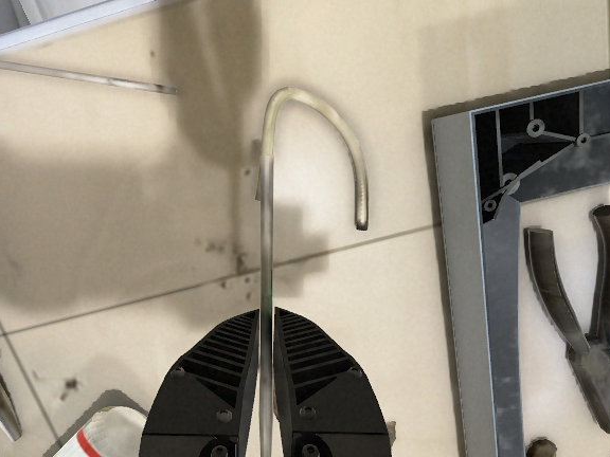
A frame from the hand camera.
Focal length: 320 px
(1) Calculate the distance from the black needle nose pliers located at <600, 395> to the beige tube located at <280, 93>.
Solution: ~11.2 inches
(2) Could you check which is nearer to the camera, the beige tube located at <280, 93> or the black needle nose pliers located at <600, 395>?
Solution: The beige tube
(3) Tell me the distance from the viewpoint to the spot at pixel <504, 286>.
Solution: ~8.5 inches
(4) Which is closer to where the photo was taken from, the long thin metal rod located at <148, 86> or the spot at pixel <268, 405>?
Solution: The spot at pixel <268, 405>
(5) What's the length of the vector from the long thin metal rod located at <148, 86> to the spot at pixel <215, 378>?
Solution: ~6.1 inches
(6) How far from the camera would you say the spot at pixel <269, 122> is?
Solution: ~6.9 inches
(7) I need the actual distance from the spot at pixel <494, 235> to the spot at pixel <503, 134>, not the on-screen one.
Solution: ~2.4 inches
